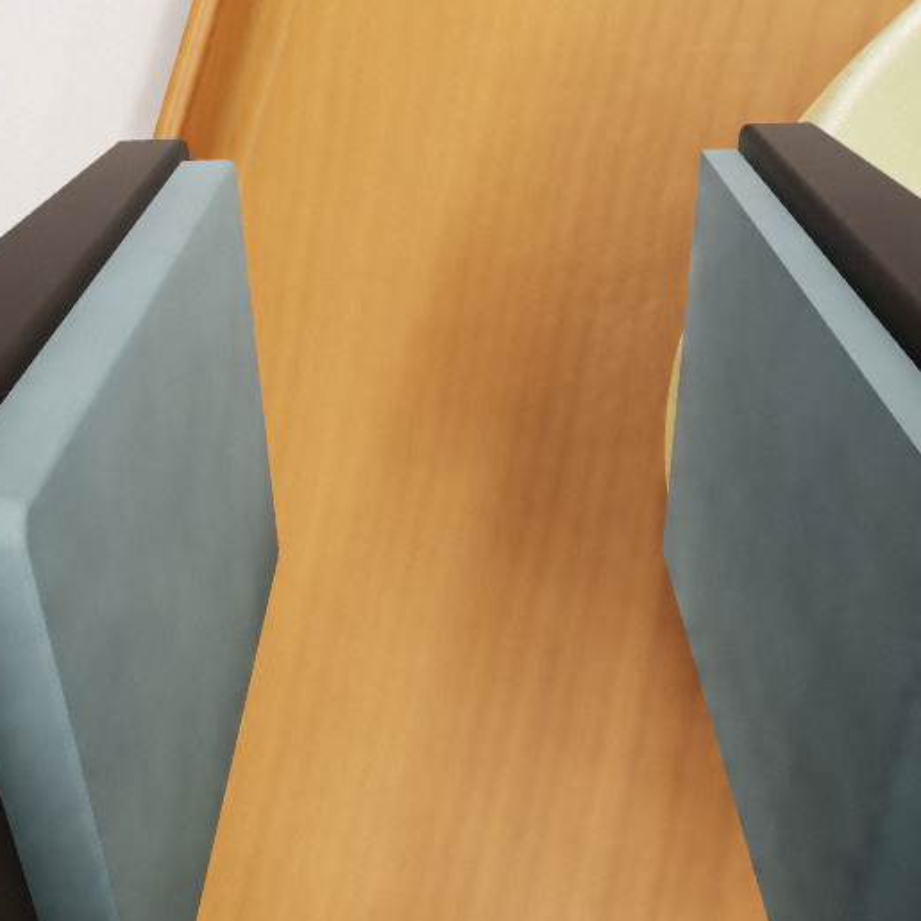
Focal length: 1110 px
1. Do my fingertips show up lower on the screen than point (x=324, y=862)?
No.
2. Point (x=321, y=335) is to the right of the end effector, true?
no
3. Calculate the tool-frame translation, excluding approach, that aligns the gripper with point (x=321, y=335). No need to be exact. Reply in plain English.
It's 2 cm to the left and 4 cm down in the gripper's frame.
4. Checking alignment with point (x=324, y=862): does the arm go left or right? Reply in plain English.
left
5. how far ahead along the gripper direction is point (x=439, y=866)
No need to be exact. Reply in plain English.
5 cm ahead.
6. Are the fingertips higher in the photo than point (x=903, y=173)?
No.
